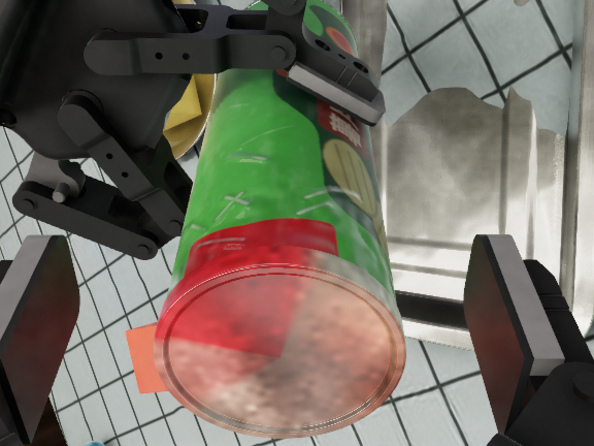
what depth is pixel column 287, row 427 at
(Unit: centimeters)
20.6 cm

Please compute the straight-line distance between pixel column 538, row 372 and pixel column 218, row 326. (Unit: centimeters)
9.0 cm

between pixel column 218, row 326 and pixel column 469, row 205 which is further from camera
pixel column 469, row 205

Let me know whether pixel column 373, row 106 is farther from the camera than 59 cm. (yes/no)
no

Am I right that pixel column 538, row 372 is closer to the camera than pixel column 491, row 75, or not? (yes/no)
yes

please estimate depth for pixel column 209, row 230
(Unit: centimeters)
18.9 cm

